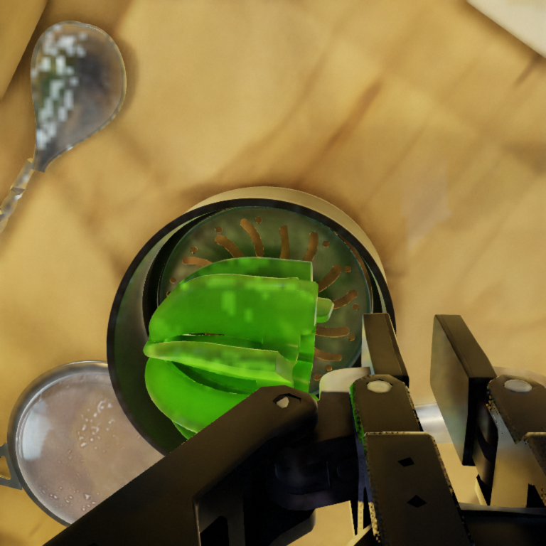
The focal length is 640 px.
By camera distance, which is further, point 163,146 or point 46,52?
point 163,146

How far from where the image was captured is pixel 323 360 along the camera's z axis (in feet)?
0.702

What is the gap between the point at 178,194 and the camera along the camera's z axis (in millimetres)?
205

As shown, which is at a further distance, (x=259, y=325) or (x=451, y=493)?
(x=259, y=325)

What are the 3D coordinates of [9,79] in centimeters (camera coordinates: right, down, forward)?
(-8.2, -6.0, 19.7)

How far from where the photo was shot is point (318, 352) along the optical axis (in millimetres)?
218

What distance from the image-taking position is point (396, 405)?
0.386ft

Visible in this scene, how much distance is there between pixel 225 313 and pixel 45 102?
3.35 inches

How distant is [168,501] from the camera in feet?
0.309

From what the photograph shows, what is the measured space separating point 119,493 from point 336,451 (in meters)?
0.042

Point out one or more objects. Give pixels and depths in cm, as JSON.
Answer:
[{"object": "long spoon", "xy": [78, 94], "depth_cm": 19.2}]

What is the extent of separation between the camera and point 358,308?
0.679ft

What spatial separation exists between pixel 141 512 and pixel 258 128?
131 mm

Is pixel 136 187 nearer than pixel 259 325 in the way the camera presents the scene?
No

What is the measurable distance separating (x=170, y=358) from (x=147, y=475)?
6.7cm

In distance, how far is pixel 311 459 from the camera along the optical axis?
0.118 metres

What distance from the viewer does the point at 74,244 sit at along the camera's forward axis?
0.702 ft

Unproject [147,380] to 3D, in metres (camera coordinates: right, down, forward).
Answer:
(-0.036, 0.031, 0.180)
